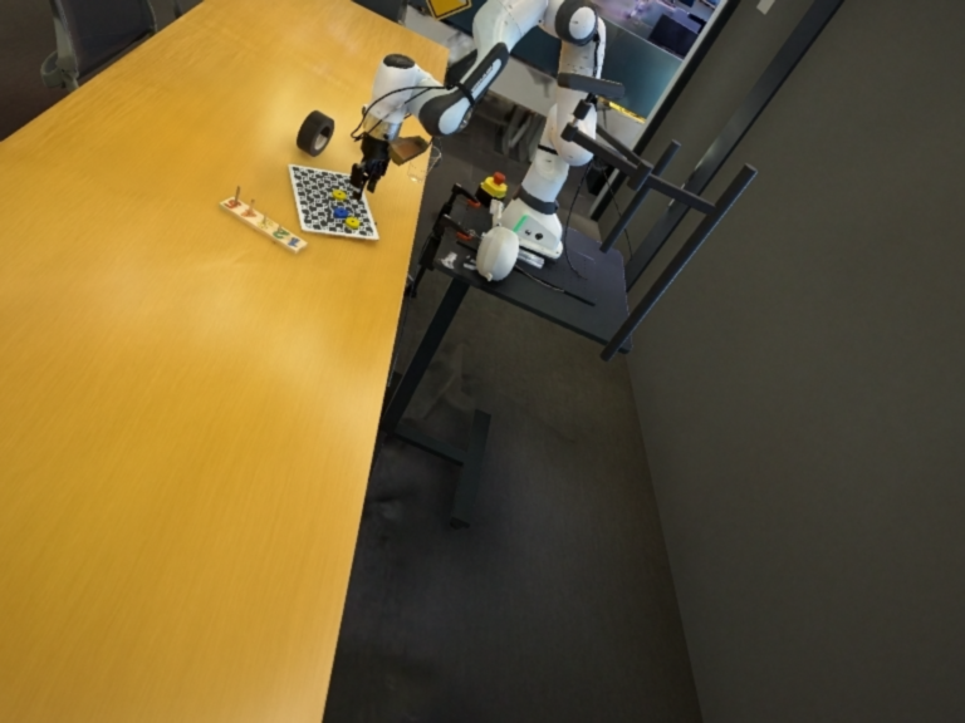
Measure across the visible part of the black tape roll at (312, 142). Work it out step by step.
Real size: about 12.2 cm
Edges: (305, 153), (325, 114)
Size in the image = sqrt((325 - 305)^2 + (153 - 114)^2) = 44 px
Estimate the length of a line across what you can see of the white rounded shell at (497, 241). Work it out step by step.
Real size: about 9.7 cm
Edges: (483, 237), (518, 247)
Size in the image = sqrt((518 - 483)^2 + (247 - 237)^2) = 36 px
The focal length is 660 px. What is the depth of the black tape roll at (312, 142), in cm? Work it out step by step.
Distance from the camera = focal length * real size / size in the image = 660 * 12.2 / 44 = 183.0 cm
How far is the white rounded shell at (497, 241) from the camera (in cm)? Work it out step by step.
Distance from the camera = focal length * real size / size in the image = 660 * 9.7 / 36 = 177.8 cm
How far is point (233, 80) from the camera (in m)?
2.05
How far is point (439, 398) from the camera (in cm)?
295.3
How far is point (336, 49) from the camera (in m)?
2.60
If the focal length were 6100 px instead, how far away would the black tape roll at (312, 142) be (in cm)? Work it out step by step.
Distance from the camera = focal length * real size / size in the image = 6100 * 12.2 / 44 = 1691.4 cm
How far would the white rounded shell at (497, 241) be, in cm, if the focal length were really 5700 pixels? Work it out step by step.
Distance from the camera = focal length * real size / size in the image = 5700 * 9.7 / 36 = 1535.8 cm
